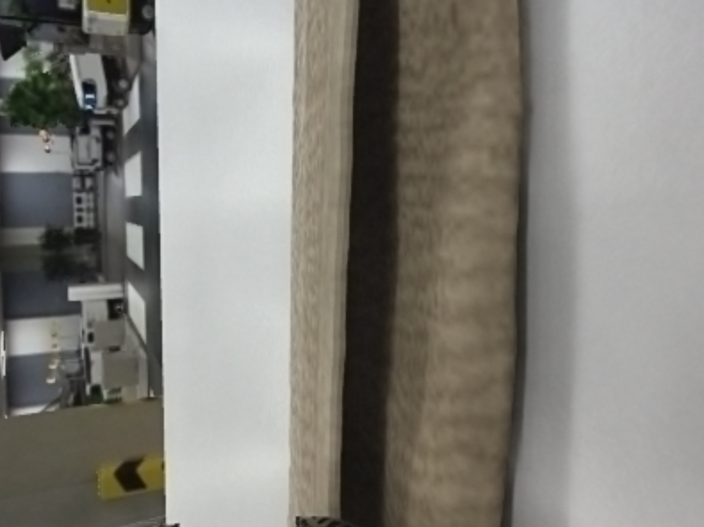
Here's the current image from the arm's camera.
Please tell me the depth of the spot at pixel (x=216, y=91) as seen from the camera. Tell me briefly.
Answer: Approximately 29.6cm.
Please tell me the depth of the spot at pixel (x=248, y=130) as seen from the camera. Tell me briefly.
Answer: Approximately 25.2cm.
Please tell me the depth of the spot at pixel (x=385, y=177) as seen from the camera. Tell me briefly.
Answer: Approximately 13.8cm.
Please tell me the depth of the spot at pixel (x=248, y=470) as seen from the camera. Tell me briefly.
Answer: Approximately 27.7cm.
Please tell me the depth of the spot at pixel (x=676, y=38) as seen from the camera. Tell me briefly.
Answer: Approximately 8.9cm.
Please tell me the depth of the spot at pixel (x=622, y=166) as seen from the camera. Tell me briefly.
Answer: Approximately 9.7cm.
